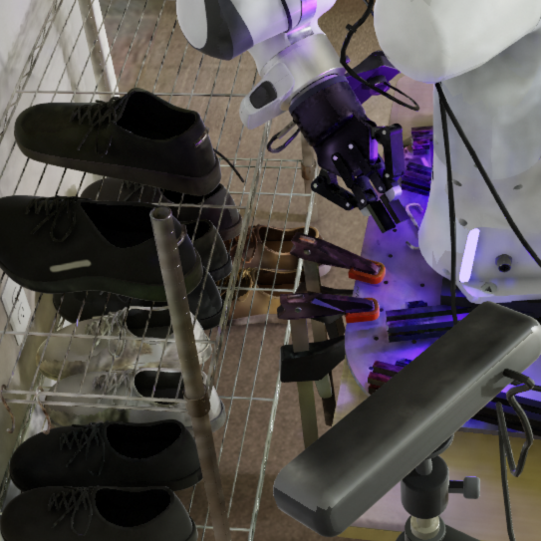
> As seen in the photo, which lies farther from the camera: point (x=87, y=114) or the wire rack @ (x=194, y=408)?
point (x=87, y=114)
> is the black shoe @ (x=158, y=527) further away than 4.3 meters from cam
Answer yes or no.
no
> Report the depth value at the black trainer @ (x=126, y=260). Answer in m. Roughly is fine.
1.6
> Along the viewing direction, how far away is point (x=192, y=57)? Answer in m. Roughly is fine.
2.9
